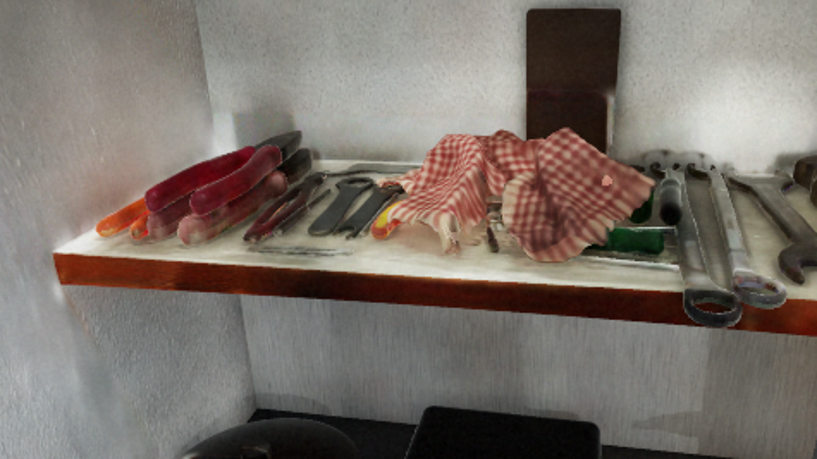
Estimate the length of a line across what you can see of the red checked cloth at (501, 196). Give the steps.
True size ≈ 19.2 cm
Edge pixels: (405, 199), (651, 192)
Size in the image = √((651 - 405)² + (199 - 192)²) = 246 px
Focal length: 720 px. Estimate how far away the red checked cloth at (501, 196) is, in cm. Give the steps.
Distance = focal length · true size / size in the image = 720 · 19.2 / 246 = 56.2 cm
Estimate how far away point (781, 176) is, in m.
0.667
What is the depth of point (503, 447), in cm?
76.1
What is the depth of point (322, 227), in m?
0.593
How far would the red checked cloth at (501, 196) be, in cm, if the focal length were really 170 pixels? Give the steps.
Distance = focal length · true size / size in the image = 170 · 19.2 / 246 = 13.3 cm
